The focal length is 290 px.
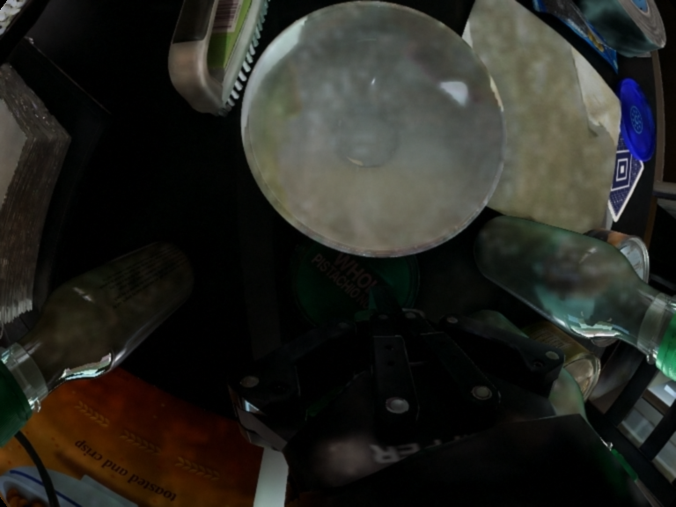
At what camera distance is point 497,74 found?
149 mm

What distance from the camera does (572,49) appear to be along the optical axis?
140 millimetres

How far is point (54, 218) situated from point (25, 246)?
1.36 inches

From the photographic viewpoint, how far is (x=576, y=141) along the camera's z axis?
0.153 meters

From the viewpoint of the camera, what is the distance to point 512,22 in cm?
13.9

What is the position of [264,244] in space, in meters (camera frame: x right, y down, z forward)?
(-0.047, -0.006, 0.181)

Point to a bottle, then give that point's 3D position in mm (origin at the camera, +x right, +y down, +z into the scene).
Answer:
(151, 279), at (-99, 14, 130)

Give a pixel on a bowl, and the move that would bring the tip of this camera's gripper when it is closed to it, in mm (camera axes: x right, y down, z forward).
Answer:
(389, 93), offset (5, -120, -24)

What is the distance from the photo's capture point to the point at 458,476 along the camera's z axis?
0.096ft

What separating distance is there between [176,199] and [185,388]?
0.162 metres

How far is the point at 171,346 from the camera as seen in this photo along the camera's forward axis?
0.198 metres

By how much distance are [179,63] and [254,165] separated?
0.221 ft

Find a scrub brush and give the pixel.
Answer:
[202, 41]

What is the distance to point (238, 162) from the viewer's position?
0.167 metres

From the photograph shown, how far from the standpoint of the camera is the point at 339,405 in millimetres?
74

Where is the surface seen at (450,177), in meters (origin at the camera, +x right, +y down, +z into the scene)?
(0.059, -0.040, 0.139)

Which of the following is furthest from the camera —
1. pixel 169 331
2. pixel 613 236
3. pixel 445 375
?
pixel 169 331

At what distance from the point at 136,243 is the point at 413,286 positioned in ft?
0.659

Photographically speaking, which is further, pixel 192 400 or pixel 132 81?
pixel 192 400

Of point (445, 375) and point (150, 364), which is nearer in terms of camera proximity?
point (445, 375)
